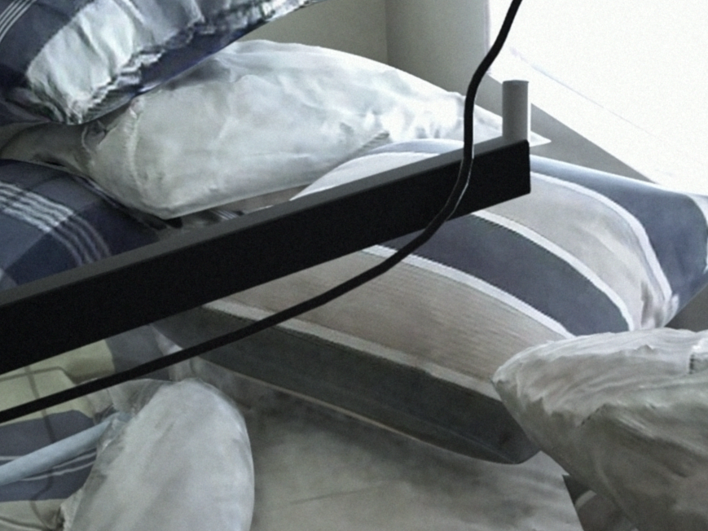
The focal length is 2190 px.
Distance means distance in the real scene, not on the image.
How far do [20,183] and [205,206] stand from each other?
23.1cm

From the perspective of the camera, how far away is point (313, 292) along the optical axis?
1873mm

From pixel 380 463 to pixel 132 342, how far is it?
0.343m

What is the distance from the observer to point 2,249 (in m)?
2.134

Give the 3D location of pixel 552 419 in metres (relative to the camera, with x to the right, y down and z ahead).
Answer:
(0.130, 0.100, 1.427)

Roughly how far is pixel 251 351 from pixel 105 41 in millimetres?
490

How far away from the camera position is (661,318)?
71.80 inches

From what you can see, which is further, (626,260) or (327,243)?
(626,260)

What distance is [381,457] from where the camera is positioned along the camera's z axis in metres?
1.890

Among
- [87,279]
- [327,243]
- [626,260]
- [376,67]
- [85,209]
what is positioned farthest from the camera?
[376,67]

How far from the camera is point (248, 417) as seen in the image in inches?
76.67

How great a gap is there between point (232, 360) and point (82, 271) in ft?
3.410

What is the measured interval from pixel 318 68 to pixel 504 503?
2.435ft

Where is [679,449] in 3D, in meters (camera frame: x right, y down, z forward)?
(0.197, 0.112, 1.324)

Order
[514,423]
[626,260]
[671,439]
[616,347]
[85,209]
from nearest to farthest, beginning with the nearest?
[671,439] → [616,347] → [514,423] → [626,260] → [85,209]

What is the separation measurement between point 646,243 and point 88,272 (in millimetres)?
1037

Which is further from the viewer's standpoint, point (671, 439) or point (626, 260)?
point (626, 260)

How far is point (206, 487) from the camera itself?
5.678 feet

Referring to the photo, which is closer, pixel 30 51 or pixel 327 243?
pixel 327 243

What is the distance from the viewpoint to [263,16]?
2.360 meters

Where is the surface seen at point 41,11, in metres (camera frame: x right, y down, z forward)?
(-0.321, -0.261, 2.253)

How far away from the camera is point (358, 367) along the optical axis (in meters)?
1.828

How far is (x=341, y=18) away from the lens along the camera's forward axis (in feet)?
10.733
